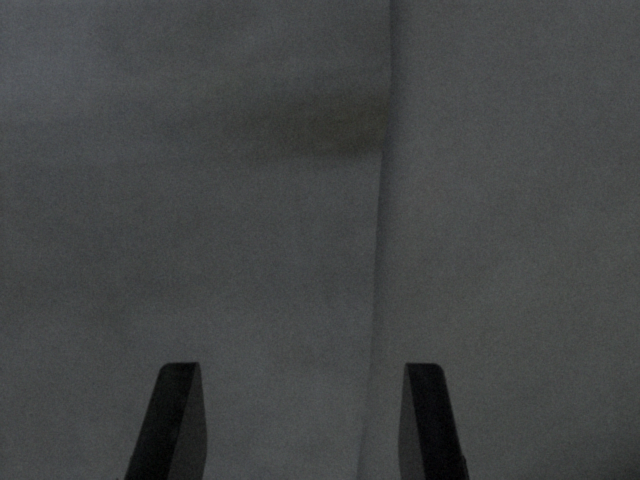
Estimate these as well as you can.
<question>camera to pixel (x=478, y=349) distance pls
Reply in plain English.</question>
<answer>Maybe 0.265 m.</answer>
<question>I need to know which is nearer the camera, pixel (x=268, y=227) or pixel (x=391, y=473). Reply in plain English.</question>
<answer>Looks like pixel (x=268, y=227).</answer>
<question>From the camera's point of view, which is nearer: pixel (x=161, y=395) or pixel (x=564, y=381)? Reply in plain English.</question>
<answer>Should be pixel (x=161, y=395).</answer>
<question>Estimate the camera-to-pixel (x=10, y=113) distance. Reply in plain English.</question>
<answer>It's about 0.219 m away.</answer>
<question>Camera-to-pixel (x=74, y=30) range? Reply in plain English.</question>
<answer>0.211 m or so.</answer>
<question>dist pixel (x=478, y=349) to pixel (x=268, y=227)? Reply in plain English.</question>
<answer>Close to 0.087 m.</answer>
